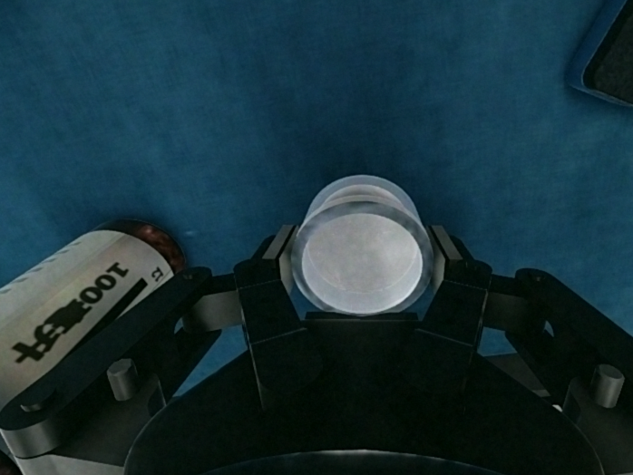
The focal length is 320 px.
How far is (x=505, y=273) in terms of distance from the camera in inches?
8.40

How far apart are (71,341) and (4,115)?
0.465 feet

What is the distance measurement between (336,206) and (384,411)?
0.259 feet

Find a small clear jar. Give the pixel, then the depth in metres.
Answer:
[325, 197], 0.145 metres

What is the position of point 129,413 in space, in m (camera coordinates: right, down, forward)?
(-0.038, 0.037, 0.077)

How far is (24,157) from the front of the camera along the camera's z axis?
21.5 cm

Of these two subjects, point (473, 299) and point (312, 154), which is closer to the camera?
point (473, 299)

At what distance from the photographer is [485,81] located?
0.155 meters

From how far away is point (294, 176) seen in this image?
0.198 m

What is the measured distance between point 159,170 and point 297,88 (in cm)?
10.0

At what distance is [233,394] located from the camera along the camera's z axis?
70 mm

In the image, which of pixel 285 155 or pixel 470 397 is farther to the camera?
pixel 285 155

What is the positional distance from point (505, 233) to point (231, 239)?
0.182m

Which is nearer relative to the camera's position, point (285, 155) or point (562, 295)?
point (562, 295)

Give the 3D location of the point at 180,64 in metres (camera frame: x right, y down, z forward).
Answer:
(-0.069, -0.092, 0.174)

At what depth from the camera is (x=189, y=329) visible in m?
0.117

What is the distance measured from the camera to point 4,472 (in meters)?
0.131

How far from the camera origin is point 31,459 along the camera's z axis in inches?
2.77
